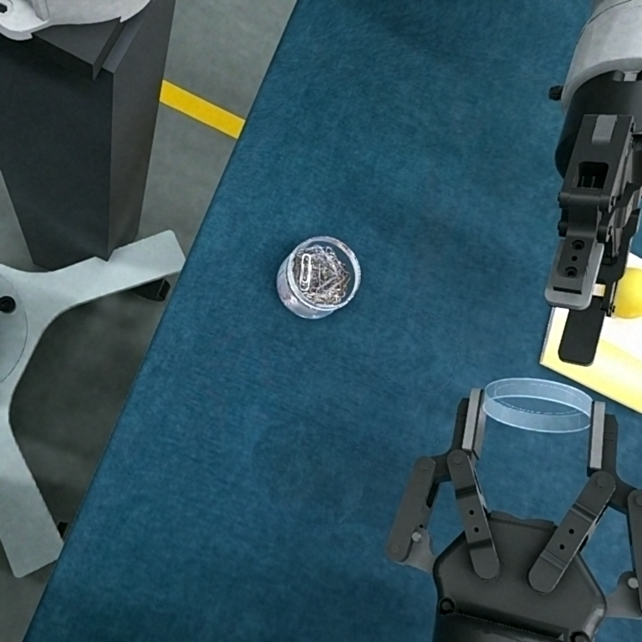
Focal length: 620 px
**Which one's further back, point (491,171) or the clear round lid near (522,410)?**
point (491,171)

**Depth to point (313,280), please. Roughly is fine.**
48 cm

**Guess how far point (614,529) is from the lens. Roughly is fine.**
56 cm

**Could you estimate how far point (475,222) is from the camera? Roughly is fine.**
58 cm

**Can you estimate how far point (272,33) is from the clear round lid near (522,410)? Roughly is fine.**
128 cm

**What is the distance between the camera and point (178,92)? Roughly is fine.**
131 cm

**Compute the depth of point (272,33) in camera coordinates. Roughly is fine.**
141 cm

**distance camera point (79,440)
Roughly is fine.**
111 cm

